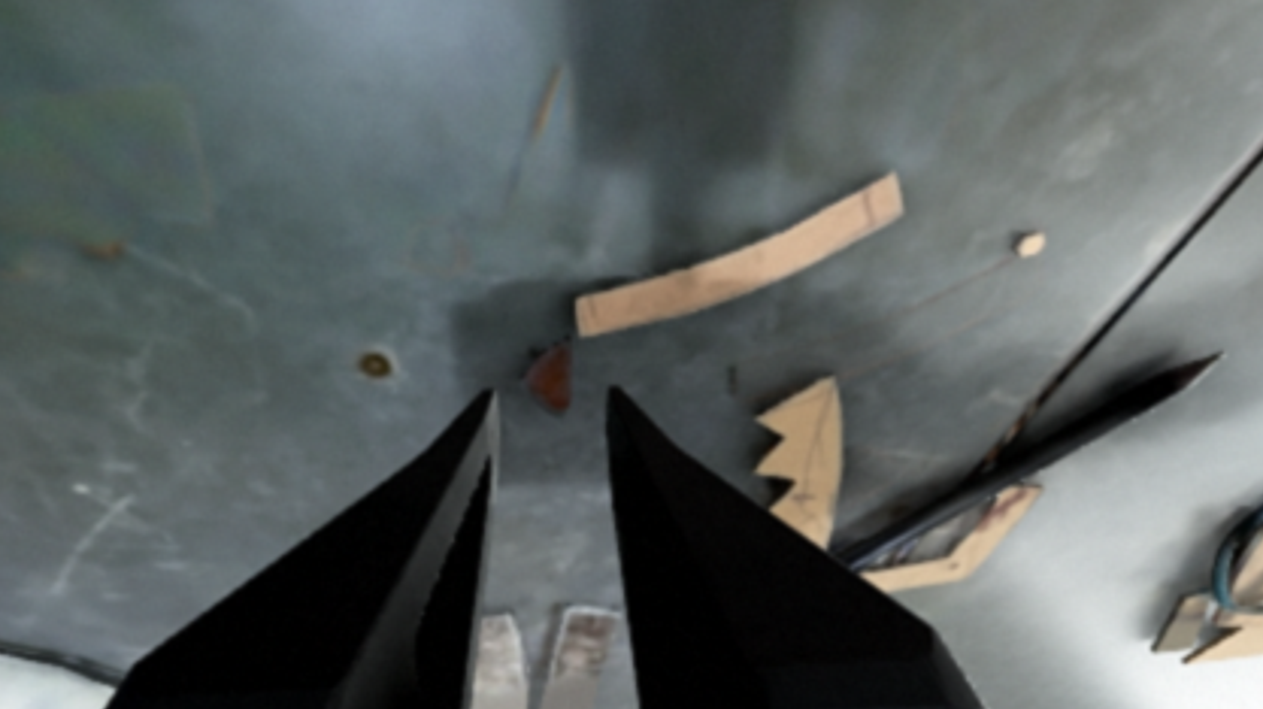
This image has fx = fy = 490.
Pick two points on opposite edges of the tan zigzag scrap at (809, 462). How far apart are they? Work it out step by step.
Actual size ≈ 3.1 cm
Edge pixels: (757, 462), (845, 462)
Size in pixels = 845 - 757 = 88 px
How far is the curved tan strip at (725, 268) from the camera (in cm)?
12.2
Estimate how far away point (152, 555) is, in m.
0.168
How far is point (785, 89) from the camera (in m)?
0.109
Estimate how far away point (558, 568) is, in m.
0.187
